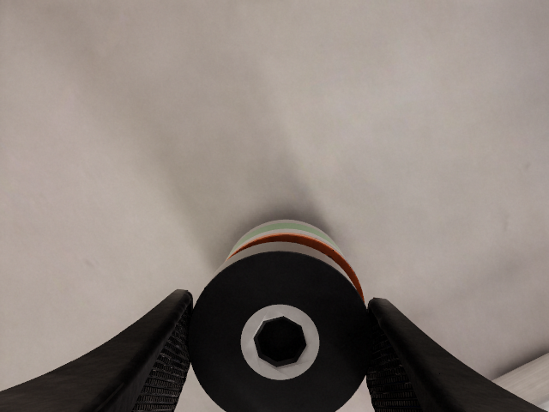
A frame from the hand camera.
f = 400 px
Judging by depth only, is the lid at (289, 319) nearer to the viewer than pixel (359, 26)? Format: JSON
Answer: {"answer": true}
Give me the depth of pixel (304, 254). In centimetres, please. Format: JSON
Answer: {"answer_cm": 10.8}
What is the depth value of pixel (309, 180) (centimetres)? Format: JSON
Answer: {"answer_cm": 16.4}
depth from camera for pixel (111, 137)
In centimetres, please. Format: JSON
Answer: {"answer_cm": 16.3}
